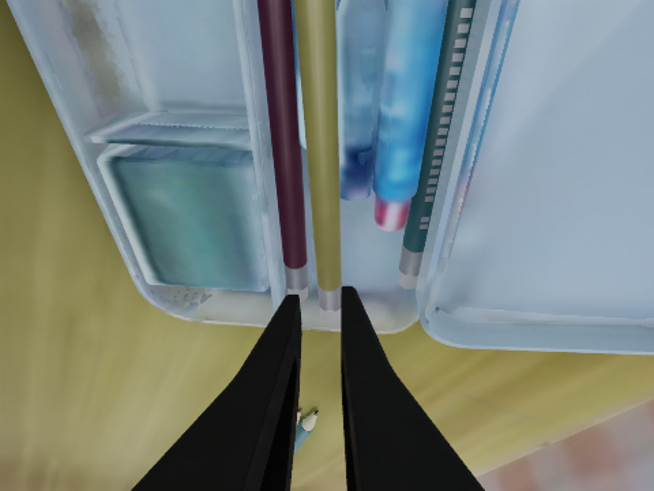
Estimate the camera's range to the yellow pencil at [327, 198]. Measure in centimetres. 10.1
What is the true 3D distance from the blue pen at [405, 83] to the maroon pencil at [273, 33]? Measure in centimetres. 2.8
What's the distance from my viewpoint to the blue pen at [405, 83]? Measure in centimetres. 8.4
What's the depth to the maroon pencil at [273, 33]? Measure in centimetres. 8.4
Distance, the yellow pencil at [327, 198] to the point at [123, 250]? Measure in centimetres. 6.0
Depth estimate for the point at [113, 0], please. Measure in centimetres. 9.0
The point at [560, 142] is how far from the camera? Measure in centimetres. 9.4
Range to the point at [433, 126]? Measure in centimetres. 9.4
